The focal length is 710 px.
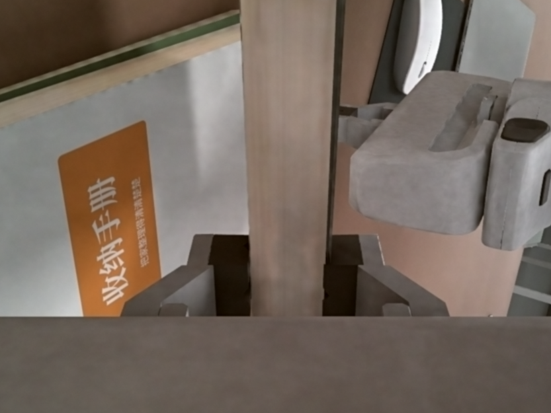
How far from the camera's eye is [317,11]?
0.447 ft

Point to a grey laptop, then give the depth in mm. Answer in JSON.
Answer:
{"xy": [501, 26], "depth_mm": 922}

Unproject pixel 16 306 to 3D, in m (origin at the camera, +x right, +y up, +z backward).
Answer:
(-0.122, -0.047, -0.340)

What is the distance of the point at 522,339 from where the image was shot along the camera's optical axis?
128 millimetres

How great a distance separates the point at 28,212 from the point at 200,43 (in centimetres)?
14.6

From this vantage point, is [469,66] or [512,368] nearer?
[512,368]

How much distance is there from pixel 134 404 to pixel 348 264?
68 mm

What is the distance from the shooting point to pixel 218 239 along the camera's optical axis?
17.9 centimetres

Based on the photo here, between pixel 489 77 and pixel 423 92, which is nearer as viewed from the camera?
pixel 423 92

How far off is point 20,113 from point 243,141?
16.8cm

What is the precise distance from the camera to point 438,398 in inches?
4.55

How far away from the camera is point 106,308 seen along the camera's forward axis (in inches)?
15.46

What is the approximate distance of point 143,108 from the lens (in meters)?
0.374

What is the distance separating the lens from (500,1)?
89.8 centimetres

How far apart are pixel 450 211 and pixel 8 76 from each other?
23.9cm

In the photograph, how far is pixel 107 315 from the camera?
39.5 centimetres

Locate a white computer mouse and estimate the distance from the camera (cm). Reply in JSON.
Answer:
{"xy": [415, 20], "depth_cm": 67.2}

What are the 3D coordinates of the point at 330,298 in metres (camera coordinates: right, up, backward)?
(0.013, -0.022, -0.172)

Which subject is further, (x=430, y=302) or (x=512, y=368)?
(x=430, y=302)
